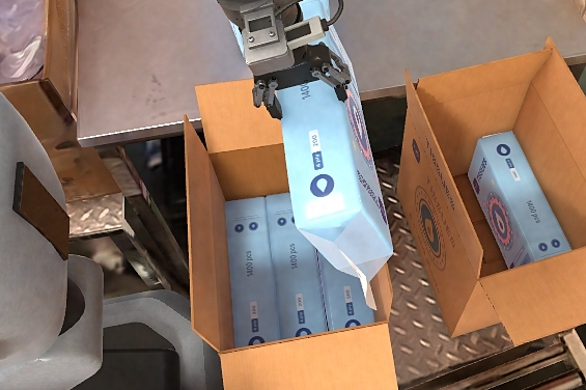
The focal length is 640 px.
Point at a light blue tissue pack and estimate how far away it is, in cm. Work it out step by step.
Position in the image: (264, 324)
Endpoints: (230, 274), (273, 270)
Size in pixels = √((273 − 230)² + (274 − 270)²) = 43 px
Physical size ≈ 8.0 cm
Depth = focal length × physical size ÷ size in pixels = 640 × 8.0 ÷ 43 = 119.1 cm
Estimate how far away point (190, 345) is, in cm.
147.7
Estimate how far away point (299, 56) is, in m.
0.713
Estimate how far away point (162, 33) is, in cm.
130.6
